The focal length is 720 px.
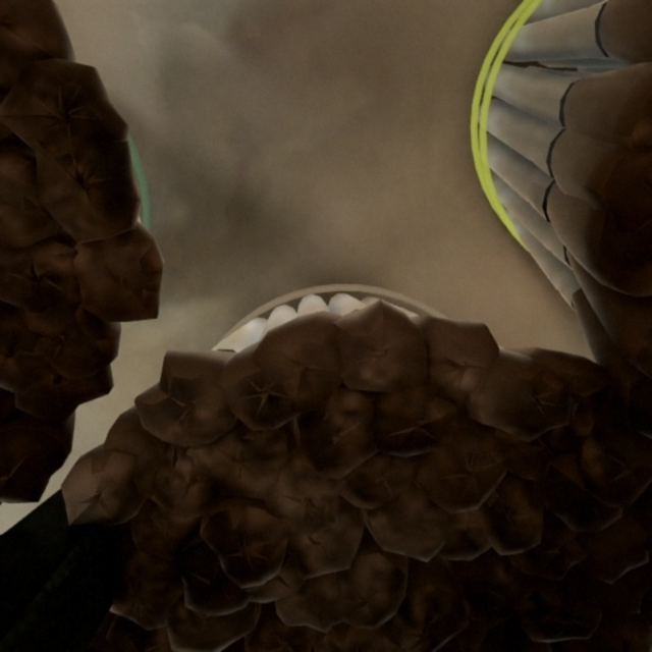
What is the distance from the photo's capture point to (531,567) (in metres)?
0.07

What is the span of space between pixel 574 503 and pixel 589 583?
11mm

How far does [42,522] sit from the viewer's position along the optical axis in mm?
69

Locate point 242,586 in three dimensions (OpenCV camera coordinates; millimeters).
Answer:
(-8, 24, 68)

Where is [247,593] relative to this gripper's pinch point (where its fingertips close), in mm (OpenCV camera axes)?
(-15, 9, -31)

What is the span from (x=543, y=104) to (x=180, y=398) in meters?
0.05

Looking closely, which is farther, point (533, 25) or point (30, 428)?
point (533, 25)

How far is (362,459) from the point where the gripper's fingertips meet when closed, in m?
0.04

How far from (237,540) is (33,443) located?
0.02m

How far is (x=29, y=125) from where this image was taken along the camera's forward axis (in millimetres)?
55

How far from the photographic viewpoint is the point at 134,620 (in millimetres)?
72

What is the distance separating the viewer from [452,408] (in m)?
0.06

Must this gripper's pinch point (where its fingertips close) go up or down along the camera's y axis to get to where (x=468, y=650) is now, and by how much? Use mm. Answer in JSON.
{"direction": "down", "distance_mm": 17}

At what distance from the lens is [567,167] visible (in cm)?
6.2

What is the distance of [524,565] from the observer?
0.07 meters

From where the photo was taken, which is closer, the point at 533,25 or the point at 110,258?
the point at 110,258

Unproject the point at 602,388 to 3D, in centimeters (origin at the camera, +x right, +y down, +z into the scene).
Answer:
(2.4, 0.6, 6.4)

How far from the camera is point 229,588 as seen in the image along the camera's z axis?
2.70 inches

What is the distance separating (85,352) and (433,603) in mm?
42

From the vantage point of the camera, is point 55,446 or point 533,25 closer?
point 55,446

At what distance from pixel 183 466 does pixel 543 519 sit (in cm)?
3.4

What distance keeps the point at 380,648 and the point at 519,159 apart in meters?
0.06

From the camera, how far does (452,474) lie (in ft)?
0.21

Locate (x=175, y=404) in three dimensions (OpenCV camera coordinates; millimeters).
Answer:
(-13, 7, 63)

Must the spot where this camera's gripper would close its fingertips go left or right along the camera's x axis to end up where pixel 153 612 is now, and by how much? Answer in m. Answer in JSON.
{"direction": "left", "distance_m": 0.024}
